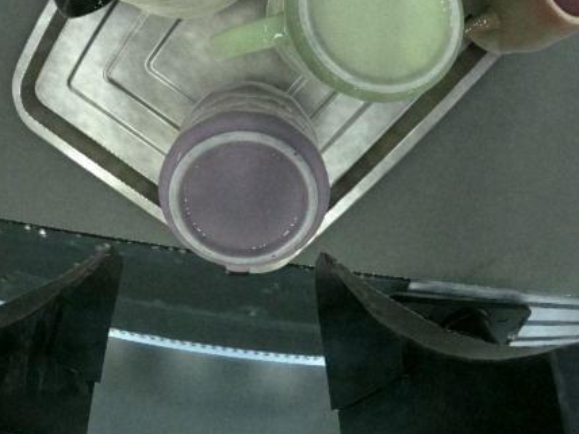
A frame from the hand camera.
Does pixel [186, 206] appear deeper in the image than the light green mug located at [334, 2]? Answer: yes
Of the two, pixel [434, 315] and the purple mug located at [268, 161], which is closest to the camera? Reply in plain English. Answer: Of pixel [434, 315] and the purple mug located at [268, 161], the one in front from the camera's view is the purple mug located at [268, 161].
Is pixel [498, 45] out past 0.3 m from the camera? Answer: no
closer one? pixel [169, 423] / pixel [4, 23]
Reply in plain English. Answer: Between pixel [169, 423] and pixel [4, 23], the one that comes first in depth is pixel [4, 23].
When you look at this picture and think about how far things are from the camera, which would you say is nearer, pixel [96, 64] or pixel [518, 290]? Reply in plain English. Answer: When pixel [96, 64] and pixel [518, 290] are compared by distance to the camera, the closer is pixel [96, 64].
